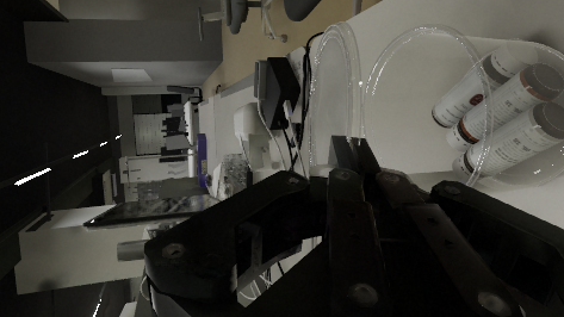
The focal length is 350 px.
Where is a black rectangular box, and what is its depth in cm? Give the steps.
Position in the image: (277, 69)
Edge pixels: (274, 129), (286, 57)
Span in pixels = √((286 − 274)² + (129 − 57)²) = 73 px
True span ≈ 14.5 cm
Depth = focal length × true span / span in pixels = 350 × 14.5 / 73 = 69.5 cm
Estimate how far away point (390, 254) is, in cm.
9.3
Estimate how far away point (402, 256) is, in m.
0.092
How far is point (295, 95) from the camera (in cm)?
64.6
